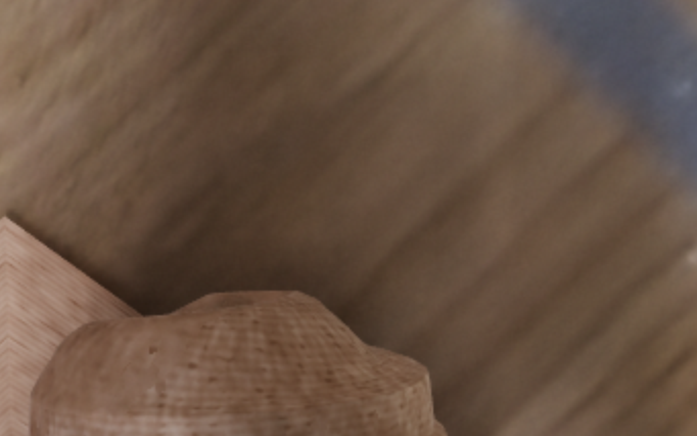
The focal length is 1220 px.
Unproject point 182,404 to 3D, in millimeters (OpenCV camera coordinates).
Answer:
(-18, 21, 134)

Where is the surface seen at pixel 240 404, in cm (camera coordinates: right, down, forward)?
(-1.2, 2.1, 13.4)

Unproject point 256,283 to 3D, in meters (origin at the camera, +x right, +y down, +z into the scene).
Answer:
(-0.014, 0.010, 0.187)

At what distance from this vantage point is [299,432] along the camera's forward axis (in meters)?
0.134

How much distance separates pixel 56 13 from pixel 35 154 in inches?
0.87

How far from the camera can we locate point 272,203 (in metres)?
0.188

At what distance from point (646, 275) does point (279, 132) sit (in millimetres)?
61

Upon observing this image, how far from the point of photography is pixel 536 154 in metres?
0.193

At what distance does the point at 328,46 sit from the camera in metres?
0.190

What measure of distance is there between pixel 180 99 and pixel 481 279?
54 millimetres

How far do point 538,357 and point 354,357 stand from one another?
53 mm

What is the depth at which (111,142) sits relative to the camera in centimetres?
18.5

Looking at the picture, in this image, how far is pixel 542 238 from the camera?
0.632 ft

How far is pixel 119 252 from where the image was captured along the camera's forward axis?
0.185 meters

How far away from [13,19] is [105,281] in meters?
0.043

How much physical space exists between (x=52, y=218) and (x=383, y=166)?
0.052 m

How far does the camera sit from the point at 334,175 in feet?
0.621

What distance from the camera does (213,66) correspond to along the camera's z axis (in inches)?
7.38
